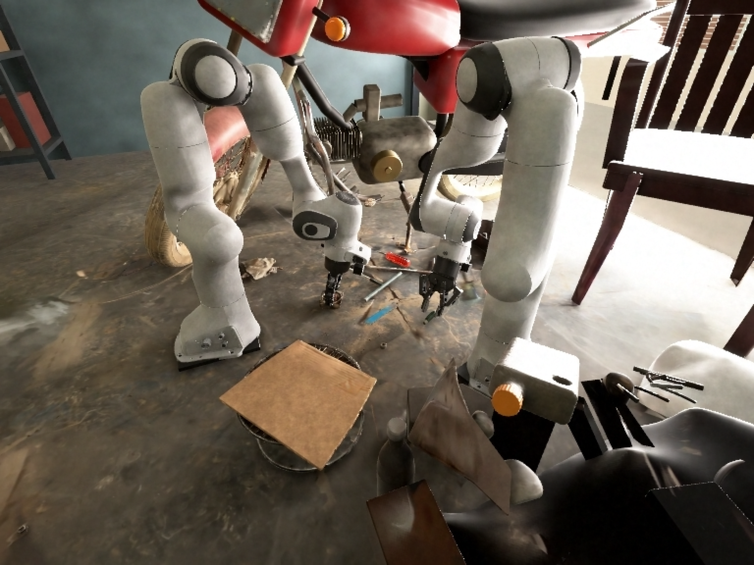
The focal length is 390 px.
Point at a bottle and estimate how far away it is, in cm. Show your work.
Pixel: (399, 465)
Endpoints: (378, 457), (413, 457)
Span in the image = 413 - 378 = 35 px
Physical span ≈ 5.4 cm
Distance = focal length × physical span / span in the image = 390 × 5.4 / 35 = 60.2 cm
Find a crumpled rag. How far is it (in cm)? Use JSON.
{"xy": [252, 268], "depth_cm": 134.3}
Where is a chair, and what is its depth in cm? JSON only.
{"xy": [647, 167], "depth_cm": 92.4}
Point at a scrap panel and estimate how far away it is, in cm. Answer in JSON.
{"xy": [432, 433], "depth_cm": 58.8}
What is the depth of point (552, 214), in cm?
67.3
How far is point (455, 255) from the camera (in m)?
1.060
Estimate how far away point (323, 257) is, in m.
1.441
